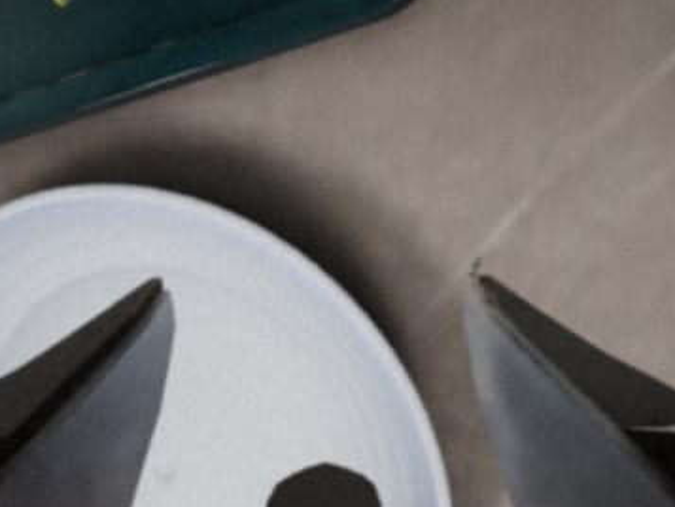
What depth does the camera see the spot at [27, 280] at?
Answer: Roughly 24.3cm.
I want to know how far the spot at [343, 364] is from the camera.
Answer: Roughly 22.1cm from the viewpoint.
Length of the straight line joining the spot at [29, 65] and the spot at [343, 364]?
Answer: ~13.5cm
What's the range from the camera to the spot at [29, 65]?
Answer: Estimated at 23.0cm.
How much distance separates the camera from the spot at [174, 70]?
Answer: It's 21.5cm away.
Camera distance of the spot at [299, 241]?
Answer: Its depth is about 22.4cm.
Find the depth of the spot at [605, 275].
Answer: 20.3cm or so.
